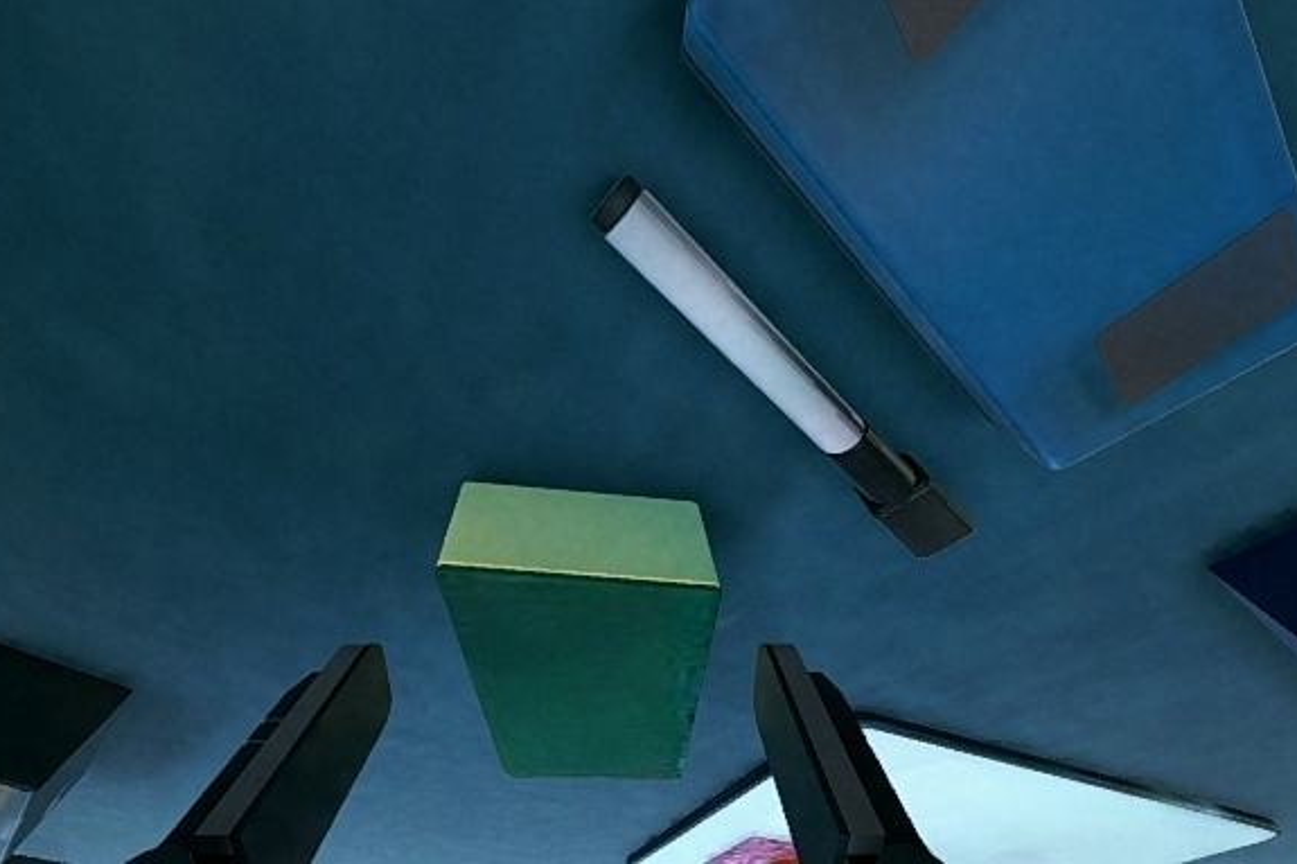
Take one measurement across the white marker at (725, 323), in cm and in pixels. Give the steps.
Actual span ≈ 1.1 cm
Opposite edges: (709, 340), (749, 300)
Span in the image = √((749 - 709)² + (340 - 300)²) = 57 px
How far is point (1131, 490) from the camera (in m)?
0.119
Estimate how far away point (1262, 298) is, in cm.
6.7
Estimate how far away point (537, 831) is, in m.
0.261
